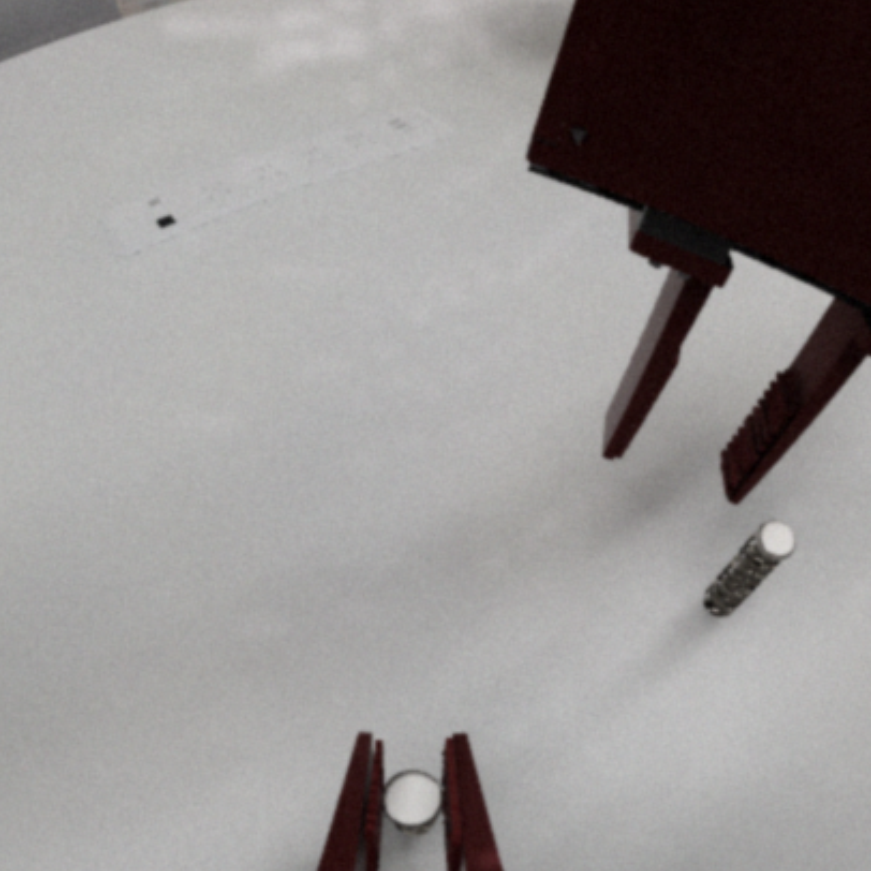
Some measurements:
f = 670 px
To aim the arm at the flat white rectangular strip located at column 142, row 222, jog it 19.9 cm left and 22.0 cm up.
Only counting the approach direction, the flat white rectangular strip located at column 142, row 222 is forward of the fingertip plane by 28.6 cm.
